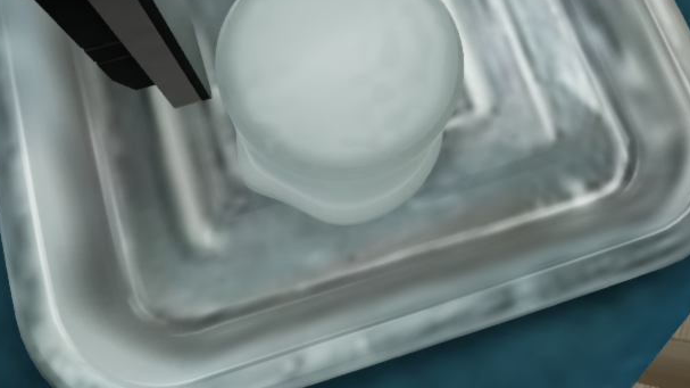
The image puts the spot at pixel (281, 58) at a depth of 104 mm.
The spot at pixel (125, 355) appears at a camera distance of 123 mm.
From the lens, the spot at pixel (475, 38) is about 157 mm away.
